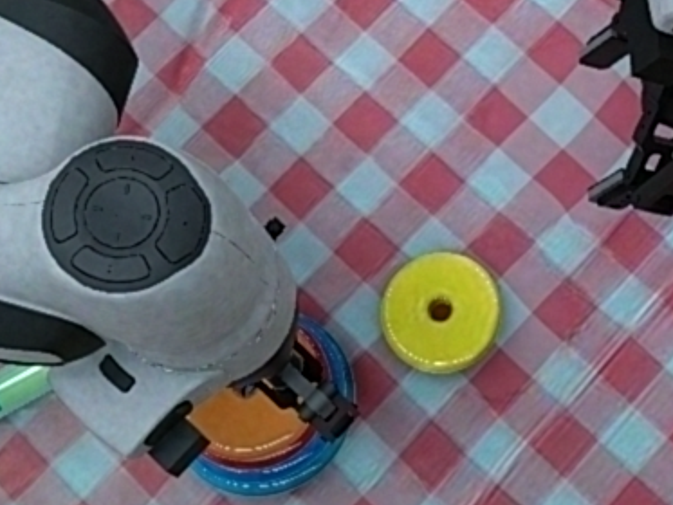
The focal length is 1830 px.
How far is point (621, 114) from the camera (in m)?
1.207
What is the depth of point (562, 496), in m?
1.126
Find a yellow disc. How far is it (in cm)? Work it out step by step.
Pixel: (408, 303)
Edge pixels: (398, 355), (483, 270)
Size in pixels = sqrt((483 - 398)^2 + (355 - 270)^2) = 120 px
Actual size ≈ 7.5 cm
Distance from the camera = focal length * actual size / size in pixels = 1830 * 7.5 / 120 = 114.4 cm
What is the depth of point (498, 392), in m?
1.148
